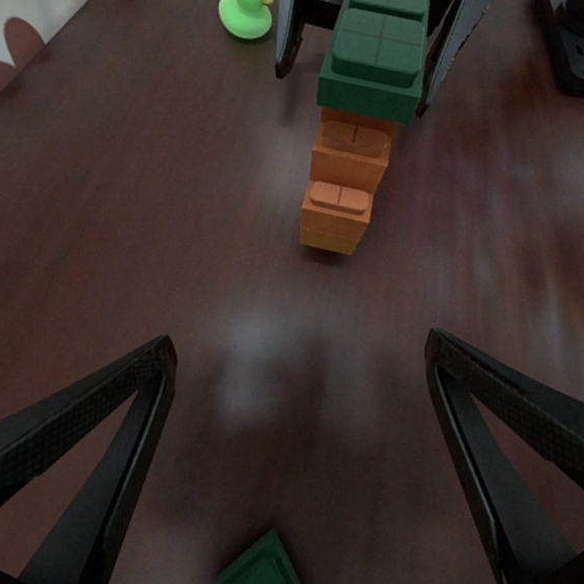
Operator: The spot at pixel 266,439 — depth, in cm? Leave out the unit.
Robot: 15.3
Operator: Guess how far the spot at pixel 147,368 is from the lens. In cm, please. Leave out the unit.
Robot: 8.6
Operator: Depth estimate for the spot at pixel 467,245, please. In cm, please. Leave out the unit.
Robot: 17.6
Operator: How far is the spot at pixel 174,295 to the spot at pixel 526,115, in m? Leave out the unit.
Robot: 0.345
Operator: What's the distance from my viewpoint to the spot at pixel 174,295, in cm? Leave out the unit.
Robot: 17.1
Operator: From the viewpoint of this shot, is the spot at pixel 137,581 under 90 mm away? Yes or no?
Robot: no
